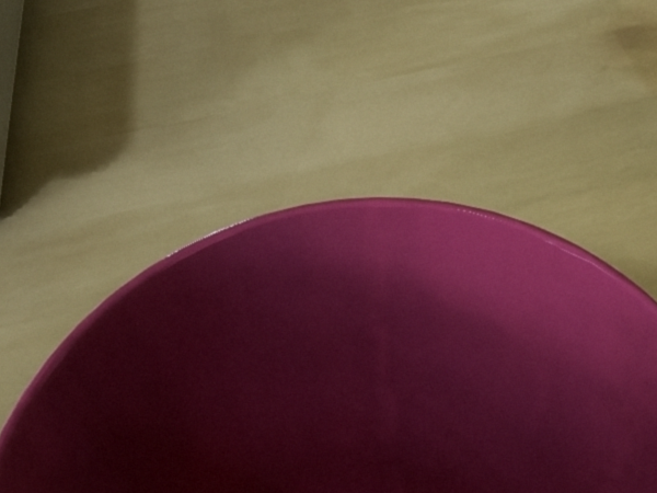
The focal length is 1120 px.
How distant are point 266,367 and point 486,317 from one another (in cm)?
3.0

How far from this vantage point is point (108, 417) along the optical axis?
5.20 inches

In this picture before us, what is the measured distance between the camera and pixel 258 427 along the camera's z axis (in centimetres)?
15.5

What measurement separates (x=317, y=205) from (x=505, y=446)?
49mm

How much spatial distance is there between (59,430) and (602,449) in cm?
6.5

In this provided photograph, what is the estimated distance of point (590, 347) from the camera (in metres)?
0.131

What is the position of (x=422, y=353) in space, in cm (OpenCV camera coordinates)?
(1.3, 1.4, 14.9)

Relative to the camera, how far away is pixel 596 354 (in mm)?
131

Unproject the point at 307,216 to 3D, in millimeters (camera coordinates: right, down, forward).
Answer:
(-2, -4, 132)

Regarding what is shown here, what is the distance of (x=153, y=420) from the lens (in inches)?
5.49

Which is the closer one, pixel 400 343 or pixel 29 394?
pixel 29 394

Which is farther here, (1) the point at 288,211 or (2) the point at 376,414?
(2) the point at 376,414

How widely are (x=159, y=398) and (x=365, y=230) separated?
32 millimetres

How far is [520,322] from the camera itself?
137 mm

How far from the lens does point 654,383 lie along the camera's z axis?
4.85 inches

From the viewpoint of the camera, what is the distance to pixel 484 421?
155 mm

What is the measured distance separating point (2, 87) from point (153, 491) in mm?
140

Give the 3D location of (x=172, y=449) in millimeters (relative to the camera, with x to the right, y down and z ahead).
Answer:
(-20, 26, 145)

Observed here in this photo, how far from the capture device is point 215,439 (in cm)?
15.1

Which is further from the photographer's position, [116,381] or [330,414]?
[330,414]
